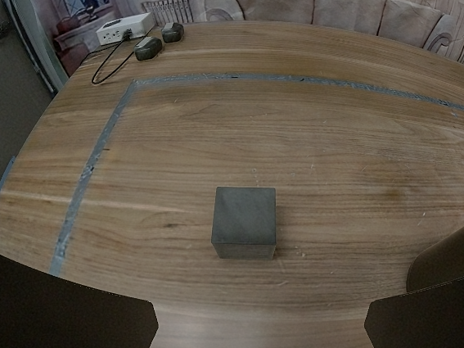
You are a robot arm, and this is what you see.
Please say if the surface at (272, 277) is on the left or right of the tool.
Confirmed: right.
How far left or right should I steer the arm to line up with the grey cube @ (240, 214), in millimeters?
It comes to 16 millimeters left.
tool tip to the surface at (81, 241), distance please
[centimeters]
The gap is 26.5 centimeters.
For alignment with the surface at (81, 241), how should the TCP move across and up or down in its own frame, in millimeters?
You'd move 209 millimeters left and 55 millimeters down.
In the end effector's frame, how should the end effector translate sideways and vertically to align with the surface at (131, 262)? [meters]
Move 0.134 meters left and 0.068 meters down.
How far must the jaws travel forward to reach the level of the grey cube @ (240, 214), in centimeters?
Looks like 13.1 centimeters.
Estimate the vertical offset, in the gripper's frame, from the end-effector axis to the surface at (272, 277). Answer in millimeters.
It's 76 millimeters down.
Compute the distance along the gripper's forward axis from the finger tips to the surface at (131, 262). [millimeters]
About 143 millimeters, forward only.
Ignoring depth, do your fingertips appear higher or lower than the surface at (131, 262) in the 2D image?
The fingertips are lower in the 2D image.
